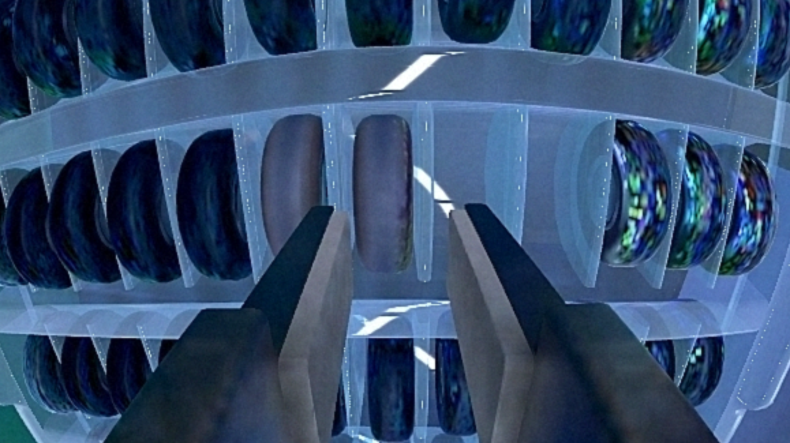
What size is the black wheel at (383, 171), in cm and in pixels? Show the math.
Physical span ≈ 4.0 cm
Opposite edges: (383, 114), (383, 273)
Span in pixels = 273 − 114 = 159 px
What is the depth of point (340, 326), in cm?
6.8
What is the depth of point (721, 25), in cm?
7.4
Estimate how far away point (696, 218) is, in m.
0.10
